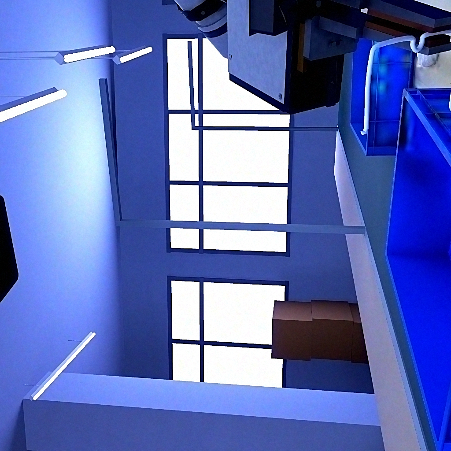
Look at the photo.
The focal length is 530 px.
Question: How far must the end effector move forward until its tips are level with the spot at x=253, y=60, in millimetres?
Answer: The forward offset of the spot at x=253, y=60 from the gripper's fingertips along the approach axis is 316 mm.

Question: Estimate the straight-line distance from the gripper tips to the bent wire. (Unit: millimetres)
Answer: The bent wire lies roughly 209 mm from the fingertips.

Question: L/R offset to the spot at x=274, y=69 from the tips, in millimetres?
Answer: The arm's lateral step to align the jaws with the spot at x=274, y=69 is 25 mm to the right.

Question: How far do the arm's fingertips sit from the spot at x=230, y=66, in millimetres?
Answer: Measured from the fingertips, the spot at x=230, y=66 is 347 mm away.

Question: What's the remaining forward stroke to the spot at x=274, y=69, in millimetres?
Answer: The spot at x=274, y=69 lies ahead of the gripper tips, along the gripper axis, by 293 mm.

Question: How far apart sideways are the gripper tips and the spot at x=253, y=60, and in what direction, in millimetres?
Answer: For the fingers to line up with the spot at x=253, y=60, the hand should shift 12 mm to the right.

